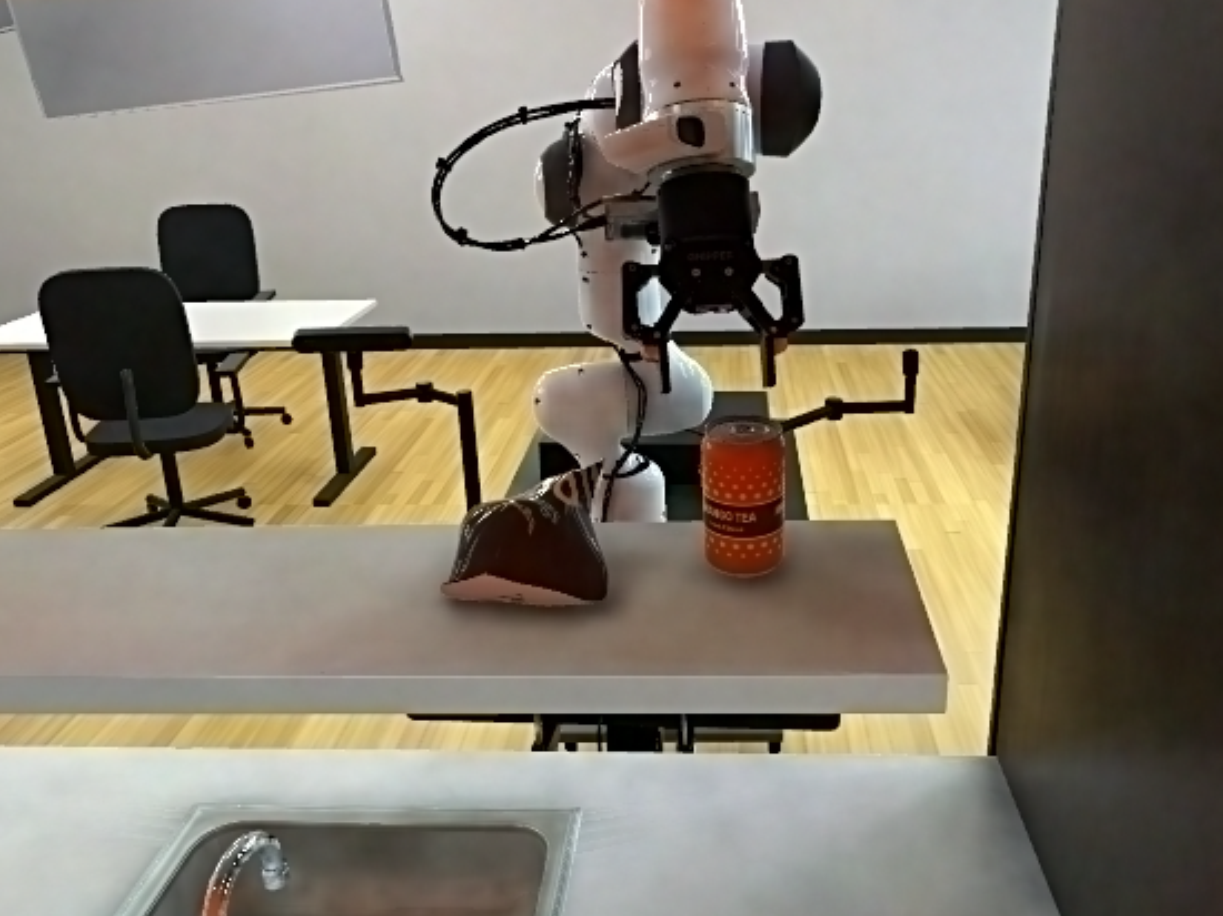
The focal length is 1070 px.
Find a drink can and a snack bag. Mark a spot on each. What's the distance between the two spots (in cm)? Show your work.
Drink can: pixel (739, 541), depth ≈ 73.0 cm
Snack bag: pixel (525, 539), depth ≈ 72.5 cm
Gap in the image plane ≈ 14.6 cm
Depth gap = 73.0 - 72.5 = 0.5 cm
Straight-line distance = √(gap in the image plane² + depth gap²) = √(14.6² + 0.5²) = 14.6 cm
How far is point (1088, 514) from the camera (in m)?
1.018
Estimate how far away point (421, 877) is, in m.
1.290
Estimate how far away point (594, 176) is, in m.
1.273
